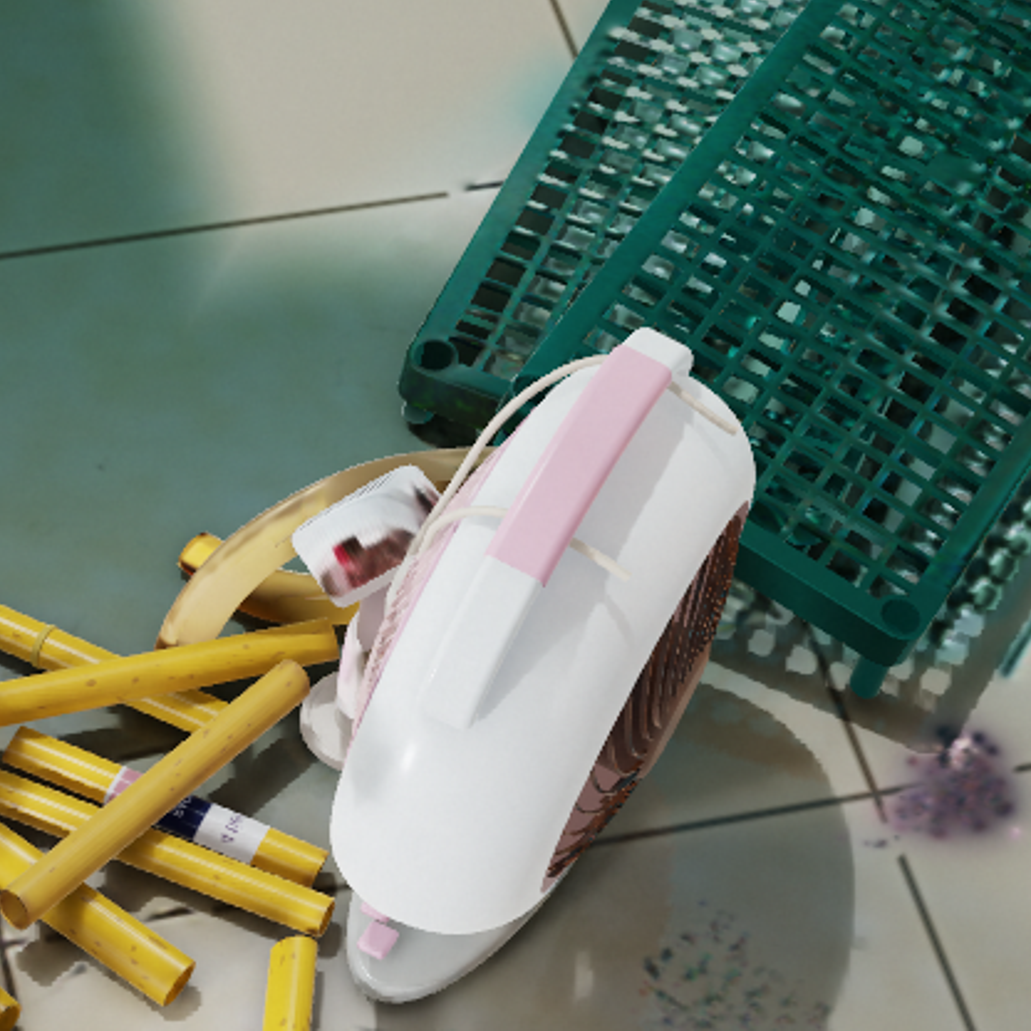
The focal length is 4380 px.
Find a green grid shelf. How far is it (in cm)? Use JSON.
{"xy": [462, 390], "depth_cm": 212.4}
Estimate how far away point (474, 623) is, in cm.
176.1
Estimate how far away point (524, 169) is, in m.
2.223
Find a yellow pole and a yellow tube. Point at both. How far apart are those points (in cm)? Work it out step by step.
Yellow pole: pixel (48, 640), depth ≈ 203.0 cm
Yellow tube: pixel (95, 848), depth ≈ 193.2 cm
Offset across the image ≈ 9.3 cm
Depth offset = 203.0 − 193.2 = 9.8 cm
Straight-line distance = √(offset across the image² + depth offset²) = √(9.3² + 9.8²) = 13.5 cm
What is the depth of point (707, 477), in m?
1.840
